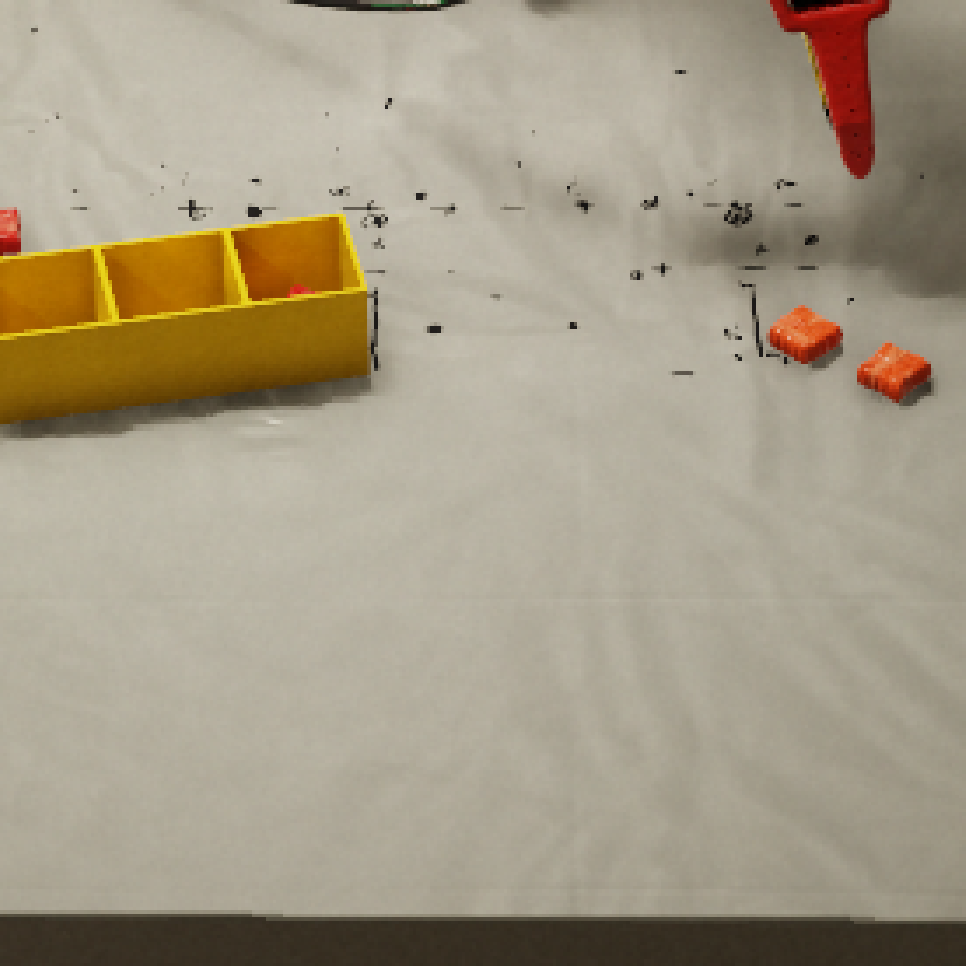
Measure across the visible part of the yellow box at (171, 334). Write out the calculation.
Actual size ≈ 6.2 cm
Edges: (158, 238), (180, 398)
Size in pixels = √((180 − 158)² + (398 − 238)²) = 162 px
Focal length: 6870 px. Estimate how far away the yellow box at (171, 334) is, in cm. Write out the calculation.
Distance = focal length × actual size / size in pixels = 6870 × 6.2 / 162 = 262.9 cm
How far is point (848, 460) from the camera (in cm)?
248.8
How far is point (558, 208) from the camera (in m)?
2.620
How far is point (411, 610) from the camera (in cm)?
243.8
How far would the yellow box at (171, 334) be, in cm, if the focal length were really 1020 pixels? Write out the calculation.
Distance = focal length × actual size / size in pixels = 1020 × 6.2 / 162 = 39.0 cm
